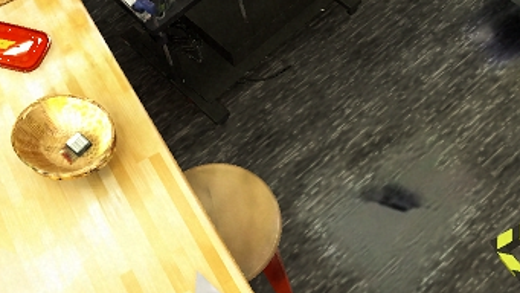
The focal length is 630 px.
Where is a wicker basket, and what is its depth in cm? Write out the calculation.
Pixel: (32, 141)
Endpoints: (10, 135), (113, 135)
Apparent size = 113 - 10 = 103 px
Actual size ≈ 21.4 cm
Distance from the camera = focal length * actual size / apparent size = 630 * 21.4 / 103 = 130.9 cm
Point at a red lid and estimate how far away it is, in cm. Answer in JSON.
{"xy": [20, 40], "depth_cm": 149.0}
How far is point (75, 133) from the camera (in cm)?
135.1
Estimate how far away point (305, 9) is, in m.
2.572
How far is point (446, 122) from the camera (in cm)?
240.7
